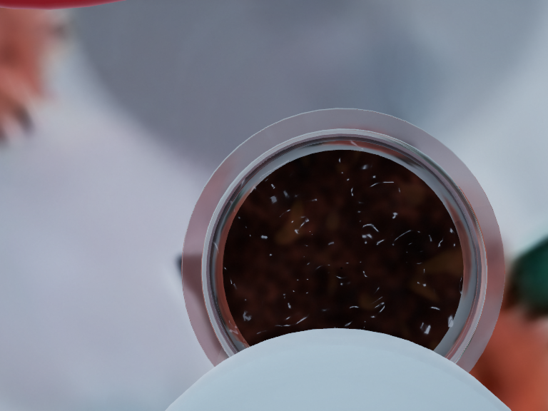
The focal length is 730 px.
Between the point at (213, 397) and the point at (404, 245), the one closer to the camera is the point at (213, 397).
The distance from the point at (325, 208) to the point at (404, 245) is 1.8 cm.
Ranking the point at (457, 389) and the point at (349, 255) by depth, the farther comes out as the point at (349, 255).
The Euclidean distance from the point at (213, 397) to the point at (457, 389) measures 2.8 cm.
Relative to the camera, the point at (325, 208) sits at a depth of 14.8 cm.
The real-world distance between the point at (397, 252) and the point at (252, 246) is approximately 3.0 cm.
